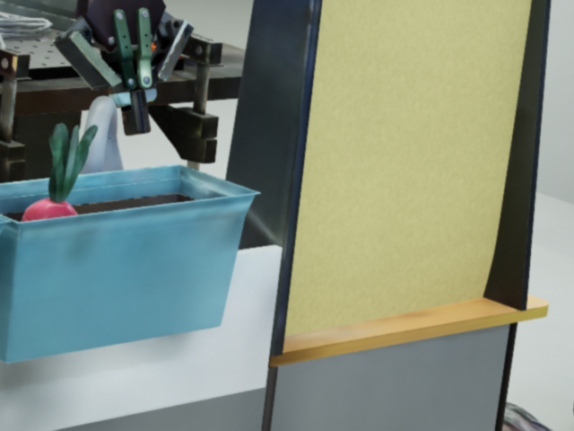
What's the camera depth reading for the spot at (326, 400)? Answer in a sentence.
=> Its depth is about 7ft.
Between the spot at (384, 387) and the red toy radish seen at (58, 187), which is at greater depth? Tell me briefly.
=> The spot at (384, 387), I'd say.
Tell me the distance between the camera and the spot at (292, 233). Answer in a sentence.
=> Its depth is about 7ft.
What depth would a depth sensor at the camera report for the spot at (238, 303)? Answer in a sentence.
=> I'd say 7ft.
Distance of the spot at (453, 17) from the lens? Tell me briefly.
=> Depth: 8ft.
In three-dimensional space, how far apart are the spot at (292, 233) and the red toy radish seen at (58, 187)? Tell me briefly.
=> Straight line: 1ft.
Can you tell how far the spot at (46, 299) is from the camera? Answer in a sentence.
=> That's 6ft.
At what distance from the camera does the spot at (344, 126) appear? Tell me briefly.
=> Roughly 7ft from the viewpoint.
